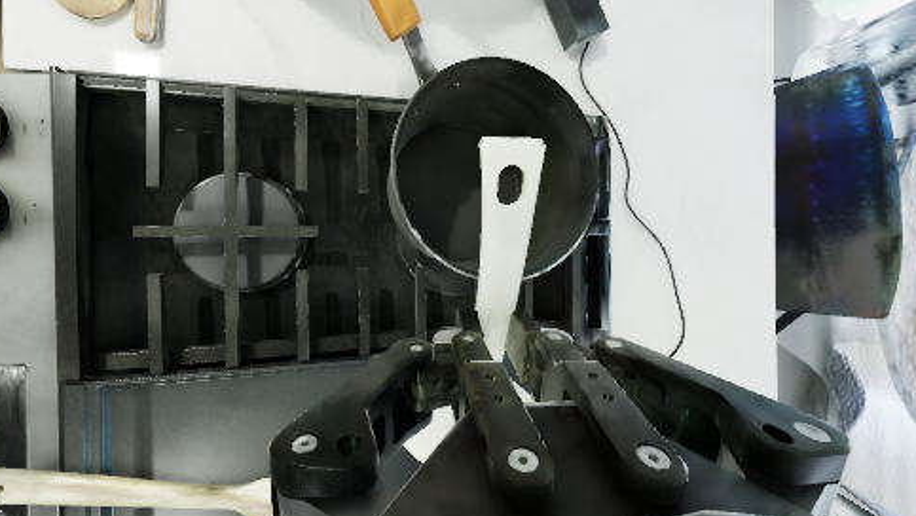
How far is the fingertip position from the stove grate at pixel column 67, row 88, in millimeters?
Distance is 381 millimeters.

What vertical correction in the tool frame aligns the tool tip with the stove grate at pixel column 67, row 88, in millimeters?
Go 131 millimeters up.

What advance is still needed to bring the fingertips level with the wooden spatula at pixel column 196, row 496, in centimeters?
It's 11.0 centimeters.

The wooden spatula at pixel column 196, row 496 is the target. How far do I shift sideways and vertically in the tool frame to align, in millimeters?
It's 227 millimeters to the left and 213 millimeters down in the gripper's frame.

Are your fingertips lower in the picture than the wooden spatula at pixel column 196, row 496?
No.

